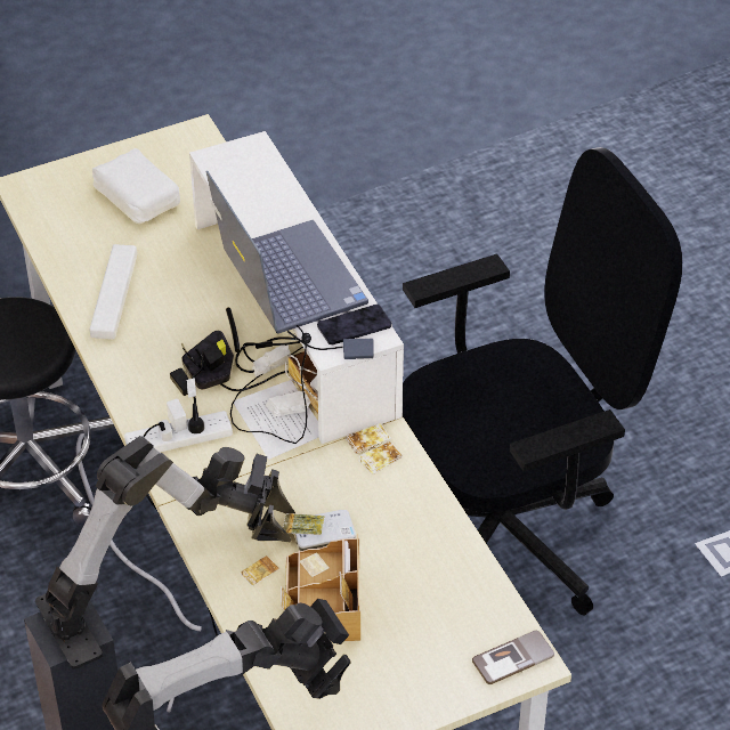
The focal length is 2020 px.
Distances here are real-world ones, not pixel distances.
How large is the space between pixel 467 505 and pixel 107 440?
1.205 m

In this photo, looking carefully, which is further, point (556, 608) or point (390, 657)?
point (556, 608)

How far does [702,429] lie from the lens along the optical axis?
5570mm

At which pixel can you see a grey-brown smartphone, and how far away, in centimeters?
(494, 658), 412.1 centimeters

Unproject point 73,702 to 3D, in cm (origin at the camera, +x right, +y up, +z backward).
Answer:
(-60.8, -70.3, -421.8)

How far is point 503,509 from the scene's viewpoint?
480.6 centimetres

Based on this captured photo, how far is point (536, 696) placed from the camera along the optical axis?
415.7cm

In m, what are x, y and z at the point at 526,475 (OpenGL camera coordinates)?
(0.385, -0.262, -4.821)

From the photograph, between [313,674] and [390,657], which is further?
[390,657]

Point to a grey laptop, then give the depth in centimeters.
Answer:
(301, 289), 452.3 centimeters

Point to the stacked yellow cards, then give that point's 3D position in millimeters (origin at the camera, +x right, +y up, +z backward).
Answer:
(388, 453), at (52, -197, -4516)

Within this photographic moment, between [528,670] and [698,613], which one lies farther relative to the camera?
[698,613]

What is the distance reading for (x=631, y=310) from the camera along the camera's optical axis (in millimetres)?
4678

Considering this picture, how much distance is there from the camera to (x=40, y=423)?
5.587m

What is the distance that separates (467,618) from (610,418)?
0.704m

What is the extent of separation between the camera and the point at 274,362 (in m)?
4.687

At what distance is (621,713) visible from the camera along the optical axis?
492.2 centimetres

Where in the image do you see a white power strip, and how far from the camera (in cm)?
(191, 427), 451.4 cm

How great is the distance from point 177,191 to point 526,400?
1.016m

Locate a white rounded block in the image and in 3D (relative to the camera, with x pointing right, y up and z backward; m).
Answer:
(128, 189), at (-0.590, 0.436, -5.037)

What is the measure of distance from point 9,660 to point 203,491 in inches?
43.75

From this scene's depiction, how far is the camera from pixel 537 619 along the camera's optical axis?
511.9cm
